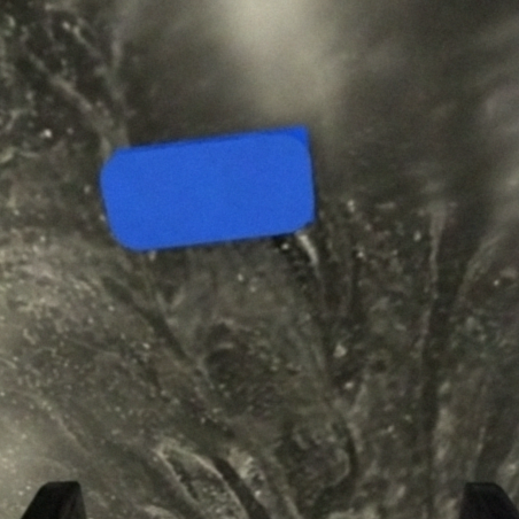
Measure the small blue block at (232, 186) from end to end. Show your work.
Real size ≈ 5.9 cm
Edge pixels: (104, 203), (312, 177)
Size in pixels = √((312 - 104)² + (203 - 177)²) = 210 px
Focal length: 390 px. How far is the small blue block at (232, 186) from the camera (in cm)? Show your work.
Depth = focal length · real size / size in pixels = 390 · 5.9 / 210 = 11.0 cm
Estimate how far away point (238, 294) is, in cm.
18.2
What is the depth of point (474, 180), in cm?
16.8
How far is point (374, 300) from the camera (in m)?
0.183
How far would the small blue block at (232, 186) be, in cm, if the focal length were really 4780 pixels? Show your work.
Depth = focal length · real size / size in pixels = 4780 · 5.9 / 210 = 134.3 cm
